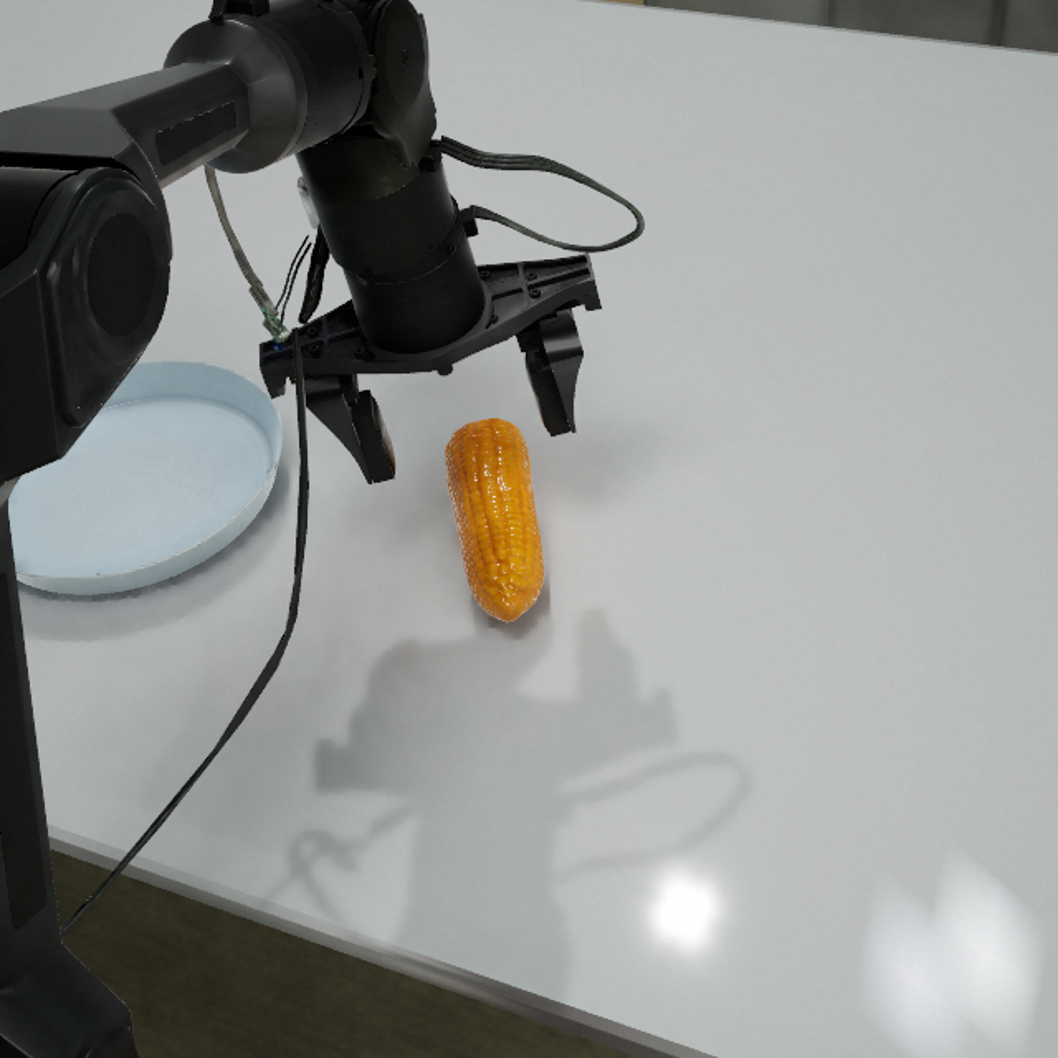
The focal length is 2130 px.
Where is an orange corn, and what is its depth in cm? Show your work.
Position in the image: (485, 526)
Edge pixels: (456, 525), (537, 515)
Span in the image = sqrt((537 - 456)^2 + (525 - 515)^2) = 82 px
True span ≈ 4.2 cm
Distance = focal length * true span / span in the image = 2130 * 4.2 / 82 = 109.1 cm
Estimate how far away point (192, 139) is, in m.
0.721
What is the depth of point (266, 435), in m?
1.165
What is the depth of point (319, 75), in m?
0.786
